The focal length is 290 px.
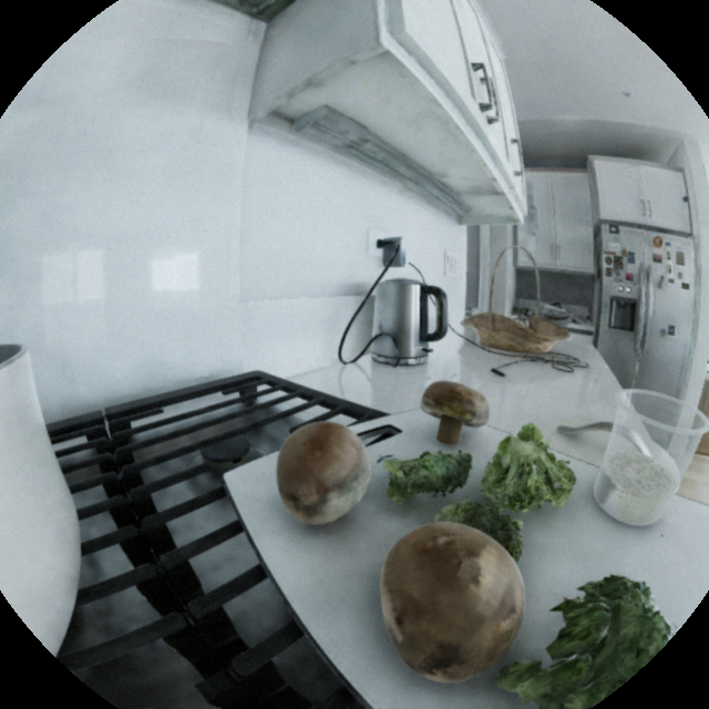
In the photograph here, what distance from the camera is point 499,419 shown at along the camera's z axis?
0.372 meters

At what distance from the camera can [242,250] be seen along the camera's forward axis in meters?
0.463

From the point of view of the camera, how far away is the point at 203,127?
0.322 metres

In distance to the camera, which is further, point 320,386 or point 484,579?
point 320,386

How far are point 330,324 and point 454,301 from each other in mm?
766

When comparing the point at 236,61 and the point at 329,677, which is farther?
the point at 236,61

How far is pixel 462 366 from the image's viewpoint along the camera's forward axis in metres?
0.648

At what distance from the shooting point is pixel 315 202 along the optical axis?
1.860 feet

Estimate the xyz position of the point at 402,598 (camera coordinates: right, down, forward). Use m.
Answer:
(0.014, 0.071, 0.064)

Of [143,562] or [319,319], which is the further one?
[319,319]

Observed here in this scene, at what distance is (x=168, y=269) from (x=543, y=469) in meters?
0.467

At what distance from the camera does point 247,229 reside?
46.2 cm

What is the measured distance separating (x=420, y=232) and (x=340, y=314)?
509mm

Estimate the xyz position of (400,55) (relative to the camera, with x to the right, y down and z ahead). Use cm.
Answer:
(6.0, -39.0, 23.7)

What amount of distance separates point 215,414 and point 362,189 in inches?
24.83

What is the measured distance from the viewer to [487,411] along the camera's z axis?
197 mm

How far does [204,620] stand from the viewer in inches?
3.09
